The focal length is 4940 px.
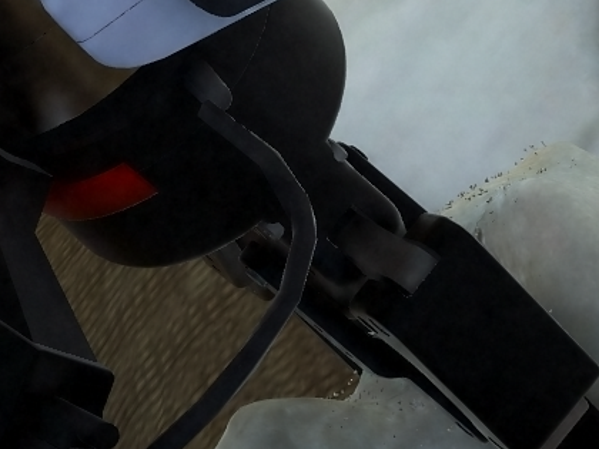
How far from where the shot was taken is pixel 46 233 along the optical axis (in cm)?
141.5

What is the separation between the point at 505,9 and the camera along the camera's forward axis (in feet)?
4.208

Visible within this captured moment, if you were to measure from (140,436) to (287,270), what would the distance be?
339 millimetres

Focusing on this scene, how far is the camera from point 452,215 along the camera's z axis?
114.3 centimetres

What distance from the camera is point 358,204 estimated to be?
1.057 meters

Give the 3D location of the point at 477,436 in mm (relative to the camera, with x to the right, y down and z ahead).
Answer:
(39, 47, 1086)

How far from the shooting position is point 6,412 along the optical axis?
3.189 ft

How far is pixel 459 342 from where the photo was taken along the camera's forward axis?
1.045 meters

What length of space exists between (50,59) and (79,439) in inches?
3.24

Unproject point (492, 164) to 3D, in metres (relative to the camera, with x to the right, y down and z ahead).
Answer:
(0.049, -0.015, 1.258)

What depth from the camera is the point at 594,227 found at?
111.6cm

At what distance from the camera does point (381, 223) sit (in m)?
1.058

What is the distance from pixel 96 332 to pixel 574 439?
0.276 metres

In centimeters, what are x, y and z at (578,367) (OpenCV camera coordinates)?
(6.0, 3.1, 106.6)

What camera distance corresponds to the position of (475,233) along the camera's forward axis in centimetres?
113.4
